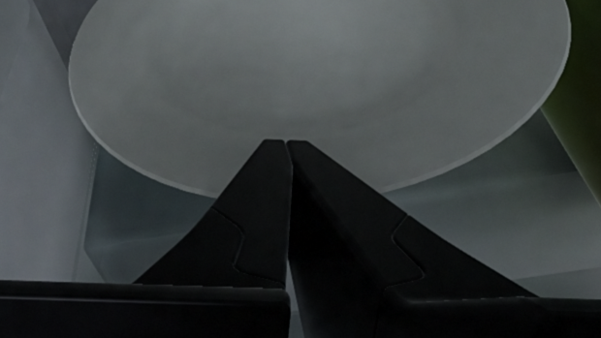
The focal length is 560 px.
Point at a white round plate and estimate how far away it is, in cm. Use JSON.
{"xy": [267, 41], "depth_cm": 19.4}
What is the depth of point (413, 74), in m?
0.168
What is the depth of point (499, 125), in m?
0.134
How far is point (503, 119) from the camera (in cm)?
13.5
